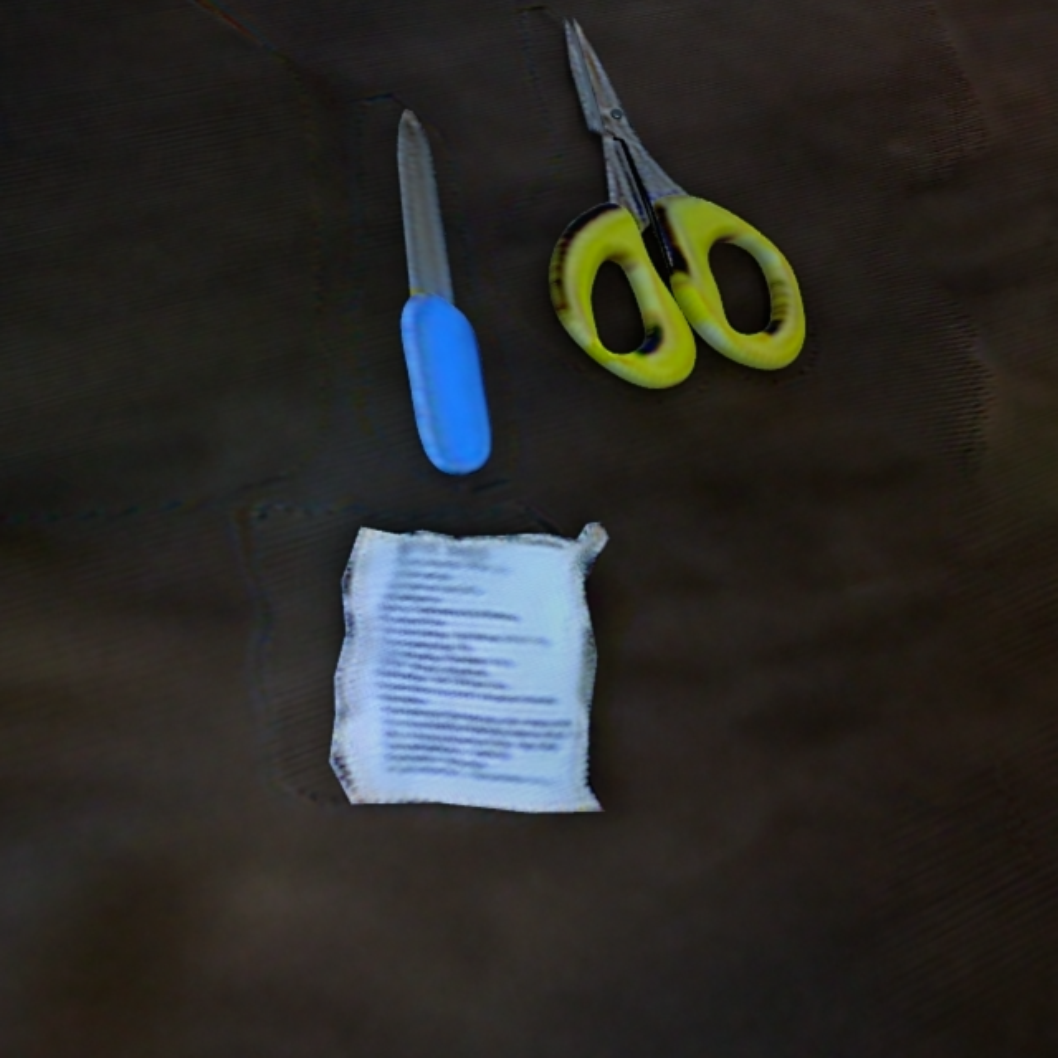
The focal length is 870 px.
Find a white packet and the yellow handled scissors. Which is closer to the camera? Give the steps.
White packet: pixel (437, 622), depth ≈ 14.6 cm
Yellow handled scissors: pixel (574, 262), depth ≈ 17.9 cm
Depths: 14.6 < 17.9
Closer: white packet
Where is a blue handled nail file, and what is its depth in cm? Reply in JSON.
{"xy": [460, 422], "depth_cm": 16.4}
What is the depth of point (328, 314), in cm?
17.3
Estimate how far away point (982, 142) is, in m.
0.217
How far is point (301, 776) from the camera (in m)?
0.140
